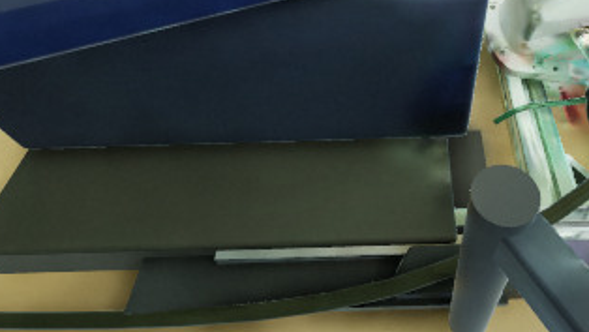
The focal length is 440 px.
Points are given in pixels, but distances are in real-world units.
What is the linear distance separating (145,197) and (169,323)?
0.350 feet

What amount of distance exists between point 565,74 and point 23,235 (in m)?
0.501

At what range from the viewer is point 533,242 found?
0.555 feet

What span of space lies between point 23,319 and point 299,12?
1.038 feet

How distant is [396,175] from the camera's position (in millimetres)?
376

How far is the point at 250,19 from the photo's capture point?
0.297 m

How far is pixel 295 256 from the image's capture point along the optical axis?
368mm

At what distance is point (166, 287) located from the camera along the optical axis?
1.285 feet

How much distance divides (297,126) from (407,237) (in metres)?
0.134

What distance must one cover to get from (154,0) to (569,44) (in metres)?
0.367

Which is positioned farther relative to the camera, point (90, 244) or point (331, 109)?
point (90, 244)

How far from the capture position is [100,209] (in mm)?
428

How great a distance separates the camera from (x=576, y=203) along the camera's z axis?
280mm

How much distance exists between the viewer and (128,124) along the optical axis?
421 millimetres

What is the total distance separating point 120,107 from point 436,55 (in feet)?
0.851

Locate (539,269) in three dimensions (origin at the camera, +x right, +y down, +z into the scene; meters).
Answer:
(0.099, 0.043, 0.165)

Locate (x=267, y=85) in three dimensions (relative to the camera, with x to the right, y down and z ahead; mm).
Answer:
(-17, -64, 351)

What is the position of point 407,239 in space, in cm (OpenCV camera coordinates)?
(9.2, 5.7, 34.4)

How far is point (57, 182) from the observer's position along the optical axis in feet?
1.491
